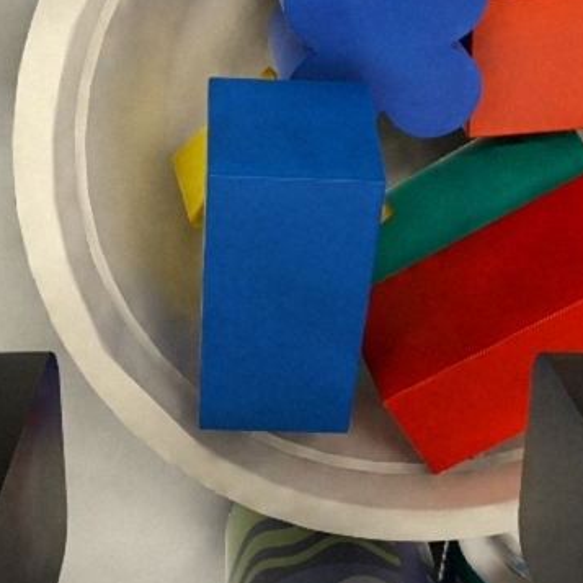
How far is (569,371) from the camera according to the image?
0.353 ft

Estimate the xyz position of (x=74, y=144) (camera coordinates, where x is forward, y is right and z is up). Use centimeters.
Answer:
(21.2, -4.0, 2.7)

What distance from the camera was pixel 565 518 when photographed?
10.4 cm

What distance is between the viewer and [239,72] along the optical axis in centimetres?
25.6

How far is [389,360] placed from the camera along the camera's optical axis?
0.745 ft

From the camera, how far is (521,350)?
0.222m

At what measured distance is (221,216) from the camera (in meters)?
0.190

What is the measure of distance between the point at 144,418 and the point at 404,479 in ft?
0.182

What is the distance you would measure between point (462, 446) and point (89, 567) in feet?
0.396

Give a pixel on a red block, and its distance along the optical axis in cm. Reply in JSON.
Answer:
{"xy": [474, 302], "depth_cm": 22.7}

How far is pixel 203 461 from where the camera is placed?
0.753 feet

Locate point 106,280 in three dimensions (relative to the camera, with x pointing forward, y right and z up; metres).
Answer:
(0.224, -0.035, 0.002)

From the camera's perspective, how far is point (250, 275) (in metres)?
0.198
